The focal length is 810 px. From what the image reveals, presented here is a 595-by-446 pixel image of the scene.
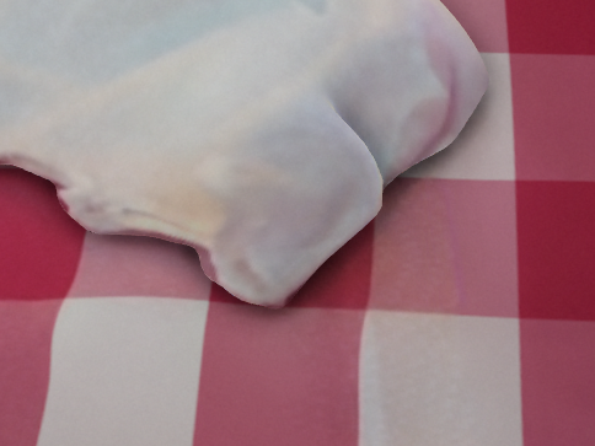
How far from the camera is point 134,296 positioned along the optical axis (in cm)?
24.0

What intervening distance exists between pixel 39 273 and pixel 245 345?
0.220 ft

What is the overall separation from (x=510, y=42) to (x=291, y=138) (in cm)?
9.6

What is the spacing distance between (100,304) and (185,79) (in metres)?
0.07

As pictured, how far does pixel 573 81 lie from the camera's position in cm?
26.6

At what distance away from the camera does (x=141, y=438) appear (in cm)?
22.3

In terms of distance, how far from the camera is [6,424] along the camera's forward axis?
0.23 m

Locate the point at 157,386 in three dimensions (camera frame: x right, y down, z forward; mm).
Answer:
(-40, 46, 229)

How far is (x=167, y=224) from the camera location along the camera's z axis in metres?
0.24

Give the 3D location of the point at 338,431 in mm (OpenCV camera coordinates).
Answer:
(11, 57, 222)

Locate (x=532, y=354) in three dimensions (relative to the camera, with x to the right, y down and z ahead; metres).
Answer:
(0.066, 0.037, 0.230)

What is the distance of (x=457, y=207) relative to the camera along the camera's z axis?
9.81 inches

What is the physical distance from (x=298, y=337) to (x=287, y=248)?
0.03 m

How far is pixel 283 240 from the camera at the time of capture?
0.750ft

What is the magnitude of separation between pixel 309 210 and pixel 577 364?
8.6cm

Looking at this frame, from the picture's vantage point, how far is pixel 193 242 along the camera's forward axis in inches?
9.41

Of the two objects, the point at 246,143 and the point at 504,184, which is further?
the point at 504,184

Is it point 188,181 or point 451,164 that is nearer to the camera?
point 188,181

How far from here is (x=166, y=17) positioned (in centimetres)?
26.2

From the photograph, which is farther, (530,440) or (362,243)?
(362,243)
